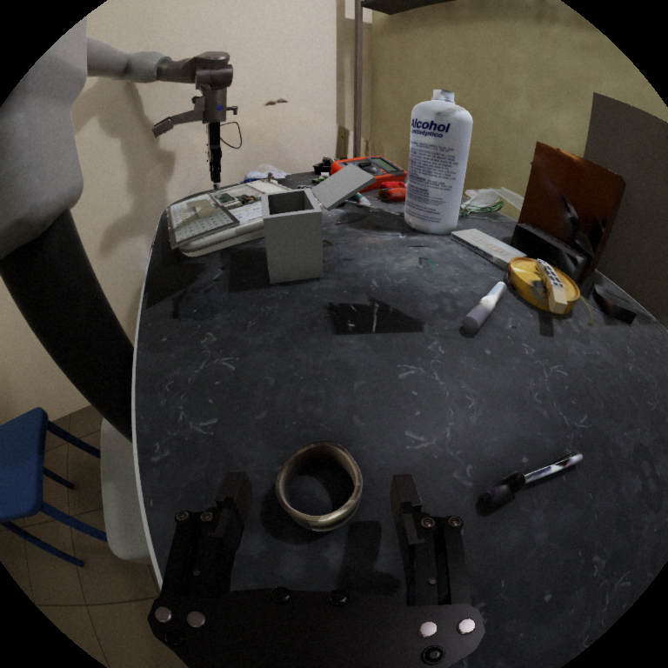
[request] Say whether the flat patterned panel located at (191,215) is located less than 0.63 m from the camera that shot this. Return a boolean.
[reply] True
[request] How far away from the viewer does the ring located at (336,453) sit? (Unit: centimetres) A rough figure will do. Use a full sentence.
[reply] The ring located at (336,453) appears at a camera distance of 13 cm.
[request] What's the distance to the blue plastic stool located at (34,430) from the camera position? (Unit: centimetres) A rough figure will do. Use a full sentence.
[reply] The range from the camera to the blue plastic stool located at (34,430) is 37 cm.
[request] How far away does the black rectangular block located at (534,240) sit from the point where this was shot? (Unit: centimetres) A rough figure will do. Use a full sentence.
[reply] The black rectangular block located at (534,240) lies at roughly 30 cm from the camera.
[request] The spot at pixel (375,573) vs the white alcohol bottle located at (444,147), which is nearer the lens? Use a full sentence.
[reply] Of the white alcohol bottle located at (444,147) and the spot at pixel (375,573), the one nearer the lens is the spot at pixel (375,573).
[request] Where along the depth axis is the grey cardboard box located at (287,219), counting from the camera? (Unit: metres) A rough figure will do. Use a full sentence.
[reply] Relative to the camera, the grey cardboard box located at (287,219) sits at a depth of 0.23 m.
